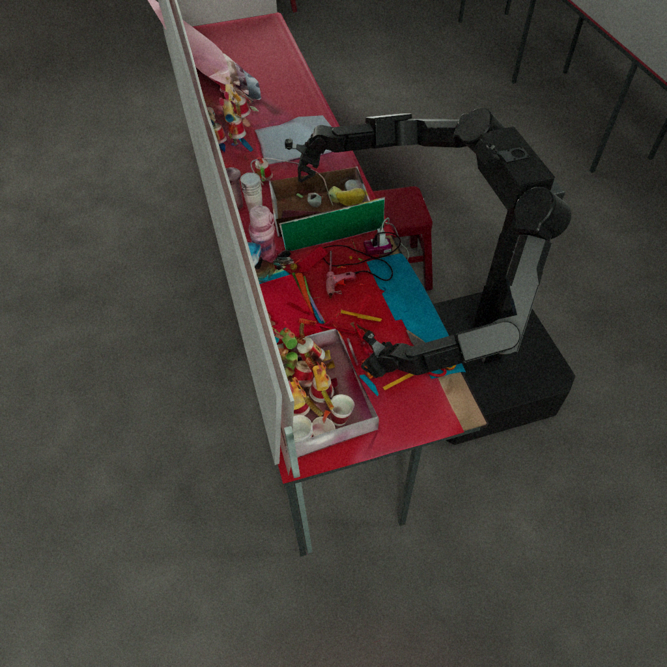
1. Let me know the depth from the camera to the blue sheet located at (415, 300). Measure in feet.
7.0 feet
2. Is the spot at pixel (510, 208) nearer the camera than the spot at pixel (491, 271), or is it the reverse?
the spot at pixel (510, 208)
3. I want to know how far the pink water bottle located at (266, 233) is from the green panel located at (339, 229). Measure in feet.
1.0 feet
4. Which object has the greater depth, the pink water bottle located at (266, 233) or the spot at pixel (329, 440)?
the pink water bottle located at (266, 233)
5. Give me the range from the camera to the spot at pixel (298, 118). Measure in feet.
9.2 feet
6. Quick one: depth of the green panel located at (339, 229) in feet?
7.5 feet
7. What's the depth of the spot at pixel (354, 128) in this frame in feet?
6.8 feet
